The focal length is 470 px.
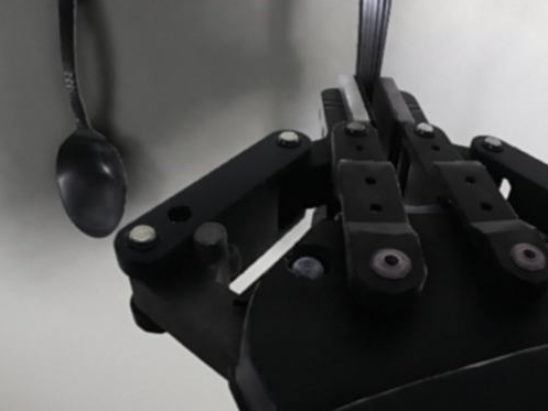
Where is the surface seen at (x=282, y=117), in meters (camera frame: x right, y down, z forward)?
(0.004, -0.043, 0.229)

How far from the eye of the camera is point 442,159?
0.372ft

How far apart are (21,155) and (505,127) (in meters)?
0.274

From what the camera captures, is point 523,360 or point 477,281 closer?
point 523,360

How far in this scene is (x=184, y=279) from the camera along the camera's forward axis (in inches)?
3.49

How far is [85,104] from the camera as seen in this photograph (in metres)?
0.226

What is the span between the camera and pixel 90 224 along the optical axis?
25.6 cm

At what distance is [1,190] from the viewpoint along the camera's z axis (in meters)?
0.265

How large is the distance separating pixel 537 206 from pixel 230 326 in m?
0.080

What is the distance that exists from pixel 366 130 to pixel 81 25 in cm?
15.5

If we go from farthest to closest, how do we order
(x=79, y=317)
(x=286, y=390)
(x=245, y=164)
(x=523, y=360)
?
1. (x=79, y=317)
2. (x=245, y=164)
3. (x=286, y=390)
4. (x=523, y=360)

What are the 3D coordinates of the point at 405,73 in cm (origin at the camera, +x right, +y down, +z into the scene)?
(6.3, -6.2, 21.3)

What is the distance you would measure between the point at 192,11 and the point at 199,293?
15.3cm

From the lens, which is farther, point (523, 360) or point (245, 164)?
point (245, 164)

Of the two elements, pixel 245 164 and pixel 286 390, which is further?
pixel 245 164

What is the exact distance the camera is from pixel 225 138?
0.237m

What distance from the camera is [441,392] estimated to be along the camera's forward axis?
1.59 inches

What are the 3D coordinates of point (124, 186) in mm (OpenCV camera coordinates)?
(-81, -9, 245)

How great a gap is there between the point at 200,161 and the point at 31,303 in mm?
204

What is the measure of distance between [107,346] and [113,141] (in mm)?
201

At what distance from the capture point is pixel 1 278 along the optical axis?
12.54 inches

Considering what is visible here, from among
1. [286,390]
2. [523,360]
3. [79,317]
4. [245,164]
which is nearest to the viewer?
[523,360]

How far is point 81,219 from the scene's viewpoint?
0.255 metres
